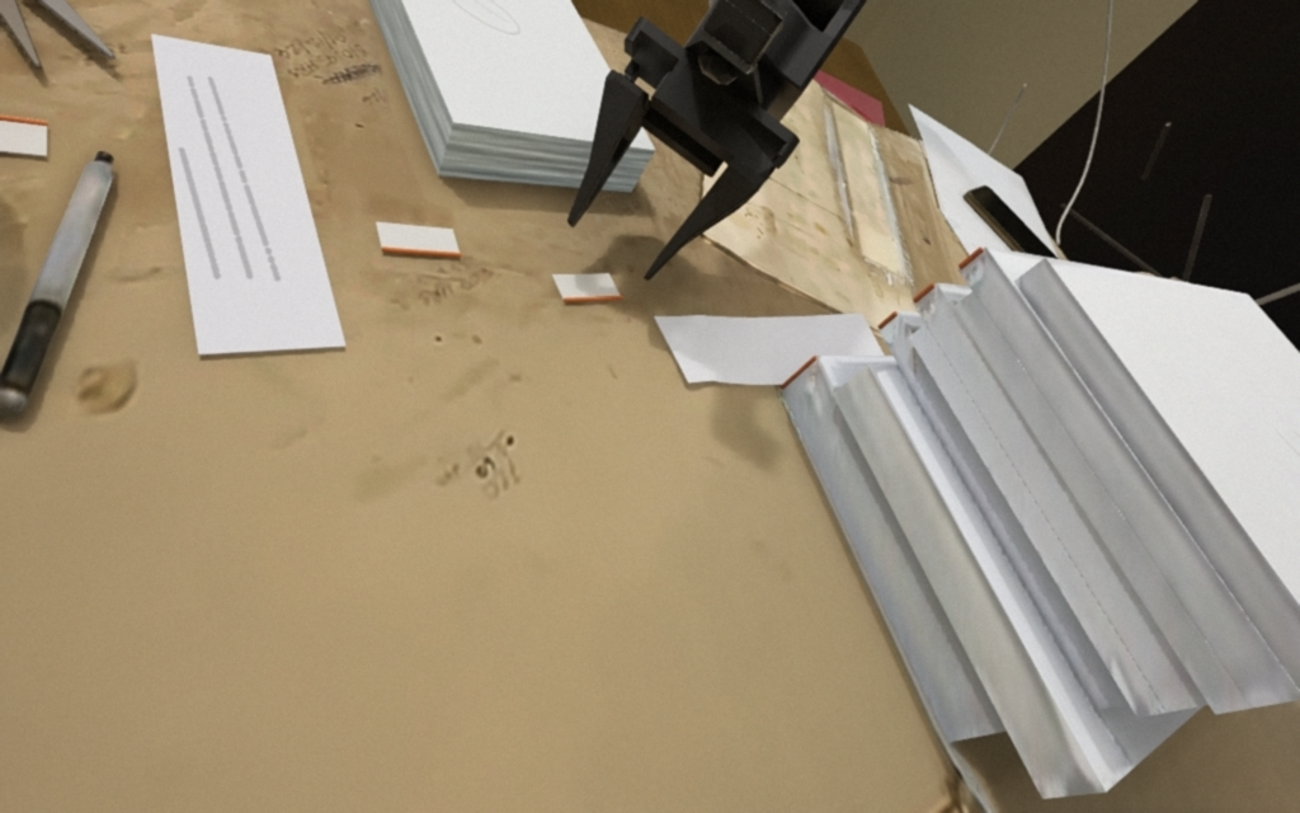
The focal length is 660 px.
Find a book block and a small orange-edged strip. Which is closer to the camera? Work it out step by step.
Book block: pixel (1056, 521), depth ≈ 29.9 cm
Small orange-edged strip: pixel (406, 241), depth ≈ 34.2 cm
Depths: 29.9 < 34.2
Closer: book block
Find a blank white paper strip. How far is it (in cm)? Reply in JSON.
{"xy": [724, 341], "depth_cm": 42.2}
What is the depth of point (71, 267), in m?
0.25
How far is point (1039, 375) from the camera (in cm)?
30.1
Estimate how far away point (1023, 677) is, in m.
0.30
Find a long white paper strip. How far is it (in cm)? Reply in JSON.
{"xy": [227, 266], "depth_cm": 28.6}
